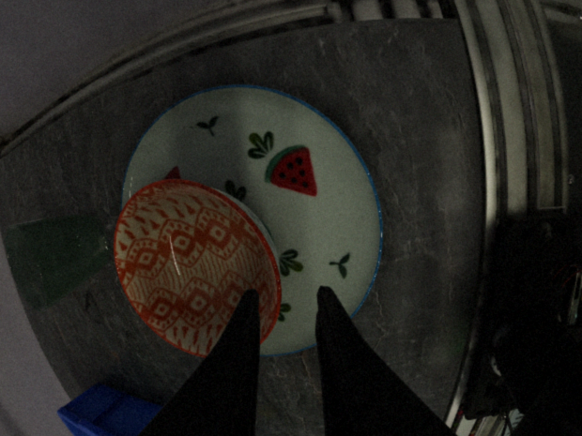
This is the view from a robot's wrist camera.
| depth at the green cup near x=80, y=241 (inches) | 8.0 |
| depth at the point at x=179, y=372 (inches) | 10.5 |
| depth at the point at x=365, y=220 (inches) | 6.9 |
| depth at the point at x=485, y=181 (inches) | 6.6 |
| depth at the point at x=114, y=249 (inches) | 6.4 |
| depth at the point at x=555, y=376 (inches) | 3.2 |
| the point at x=41, y=191 depth (from camera) (inches) | 10.4 |
